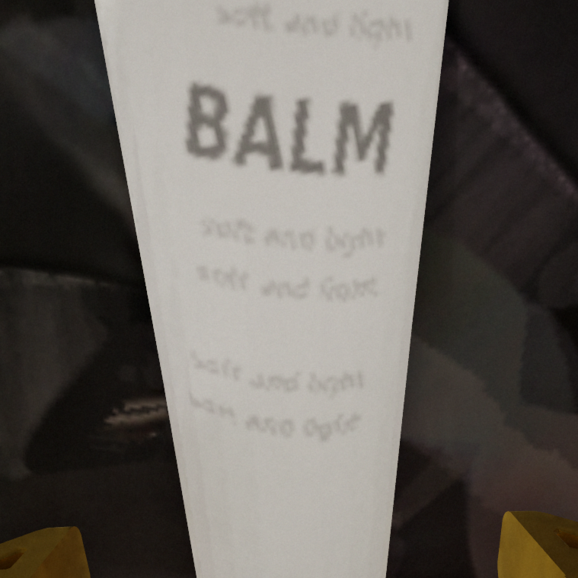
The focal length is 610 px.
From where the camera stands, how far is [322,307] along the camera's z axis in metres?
0.077

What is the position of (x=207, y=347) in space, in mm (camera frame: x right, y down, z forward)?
(-10, 8, 79)

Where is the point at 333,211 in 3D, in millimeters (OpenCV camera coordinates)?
(5, -9, 74)

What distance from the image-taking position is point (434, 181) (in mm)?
84

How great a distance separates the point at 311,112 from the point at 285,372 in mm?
32

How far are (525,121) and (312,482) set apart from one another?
0.182 feet

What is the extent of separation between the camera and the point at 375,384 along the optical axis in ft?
0.266

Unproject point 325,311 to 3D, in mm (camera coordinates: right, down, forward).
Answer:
(5, 3, 77)

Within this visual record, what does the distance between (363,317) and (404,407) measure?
28 mm

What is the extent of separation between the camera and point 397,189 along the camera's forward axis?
2.98 inches

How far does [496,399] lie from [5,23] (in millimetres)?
88

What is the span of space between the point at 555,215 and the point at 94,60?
0.065m

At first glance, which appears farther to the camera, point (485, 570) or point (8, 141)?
point (485, 570)

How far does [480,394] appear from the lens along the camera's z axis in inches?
3.86

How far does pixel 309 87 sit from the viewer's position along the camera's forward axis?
71mm

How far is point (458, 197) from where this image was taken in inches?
3.34

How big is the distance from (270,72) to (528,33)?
0.033 meters

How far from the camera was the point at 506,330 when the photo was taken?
0.093 metres

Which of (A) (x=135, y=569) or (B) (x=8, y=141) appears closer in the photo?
(B) (x=8, y=141)

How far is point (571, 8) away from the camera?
0.075 metres

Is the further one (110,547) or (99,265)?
(110,547)
